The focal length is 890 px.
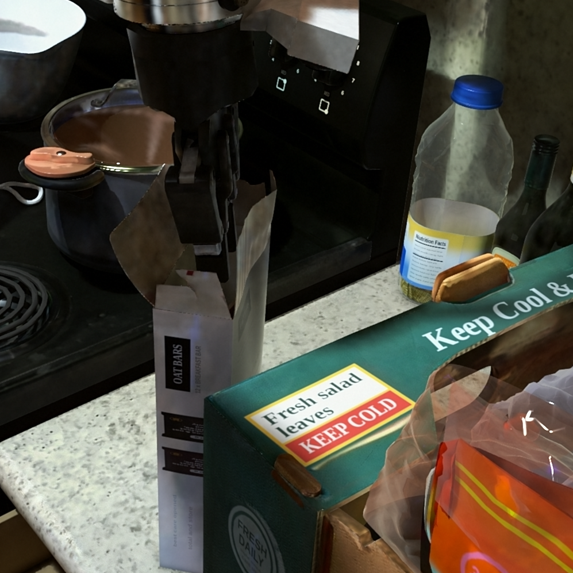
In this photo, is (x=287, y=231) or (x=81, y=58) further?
(x=81, y=58)

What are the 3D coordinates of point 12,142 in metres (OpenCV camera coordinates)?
(-0.391, -0.206, 1.276)

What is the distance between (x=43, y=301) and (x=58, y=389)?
12.0cm

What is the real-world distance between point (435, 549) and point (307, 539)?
8.9cm

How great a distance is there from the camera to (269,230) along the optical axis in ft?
2.190

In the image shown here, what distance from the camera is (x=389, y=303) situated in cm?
107.2

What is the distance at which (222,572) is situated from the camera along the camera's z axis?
0.531m

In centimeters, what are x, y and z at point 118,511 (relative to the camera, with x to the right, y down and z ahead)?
(-14.7, 19.7, 78.0)

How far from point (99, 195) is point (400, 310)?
0.378 meters

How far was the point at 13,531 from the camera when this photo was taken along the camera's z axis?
2.774ft

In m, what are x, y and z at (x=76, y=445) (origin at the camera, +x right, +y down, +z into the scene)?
(-0.199, 0.150, 0.844)

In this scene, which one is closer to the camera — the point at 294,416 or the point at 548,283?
the point at 294,416

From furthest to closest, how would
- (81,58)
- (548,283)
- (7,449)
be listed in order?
(81,58) → (7,449) → (548,283)

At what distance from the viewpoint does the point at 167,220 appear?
2.109ft

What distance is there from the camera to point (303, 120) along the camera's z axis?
1065mm

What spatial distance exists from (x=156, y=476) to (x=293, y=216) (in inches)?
16.96

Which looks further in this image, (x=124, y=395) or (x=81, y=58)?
(x=81, y=58)

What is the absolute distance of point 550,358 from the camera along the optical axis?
0.691 metres

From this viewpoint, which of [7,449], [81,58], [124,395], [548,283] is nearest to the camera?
[548,283]

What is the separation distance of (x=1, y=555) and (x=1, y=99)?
66.3 centimetres

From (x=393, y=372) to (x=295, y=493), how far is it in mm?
108

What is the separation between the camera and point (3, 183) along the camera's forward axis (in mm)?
1174

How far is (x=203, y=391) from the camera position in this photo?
2.029ft
